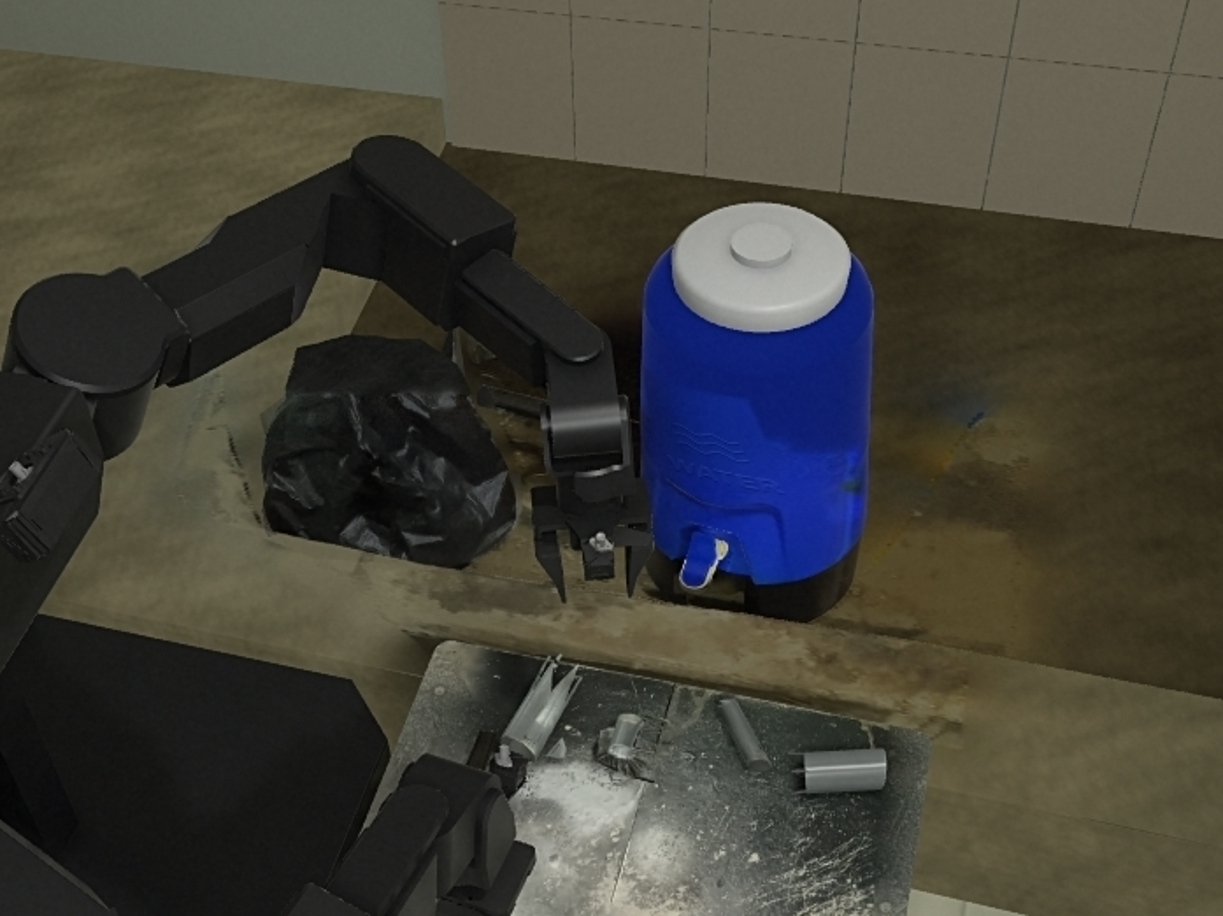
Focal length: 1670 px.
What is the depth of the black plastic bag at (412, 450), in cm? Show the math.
Physical size ≈ 26.8 cm
Edge pixels: (263, 456), (498, 447)
Apparent size = √((498 - 263)² + (456 - 447)²) = 235 px
Distance from the camera = focal length · physical size / apparent size = 1670 · 26.8 / 235 = 190.5 cm
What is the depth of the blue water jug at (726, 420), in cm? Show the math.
Physical size ≈ 23.8 cm
Edge pixels: (640, 418), (869, 425)
Apparent size = √((869 - 640)² + (425 - 418)²) = 229 px
Distance from the camera = focal length · physical size / apparent size = 1670 · 23.8 / 229 = 173.6 cm
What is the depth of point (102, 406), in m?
1.29
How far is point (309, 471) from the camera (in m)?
1.90
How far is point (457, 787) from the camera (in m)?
1.23
